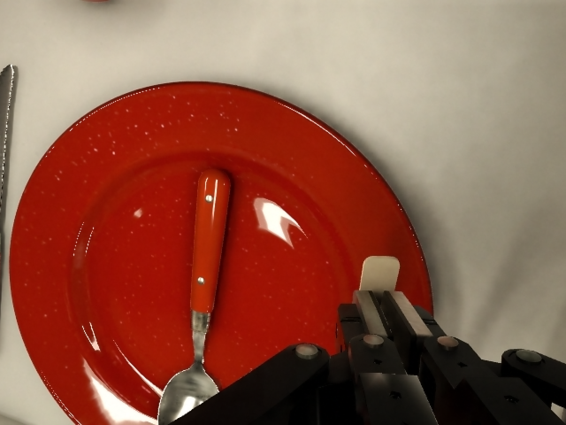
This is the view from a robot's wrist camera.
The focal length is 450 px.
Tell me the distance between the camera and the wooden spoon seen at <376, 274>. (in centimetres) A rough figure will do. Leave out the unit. 16
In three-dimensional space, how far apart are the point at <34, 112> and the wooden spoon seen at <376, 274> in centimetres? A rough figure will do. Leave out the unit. 24
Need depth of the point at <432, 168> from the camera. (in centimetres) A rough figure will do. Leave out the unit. 24
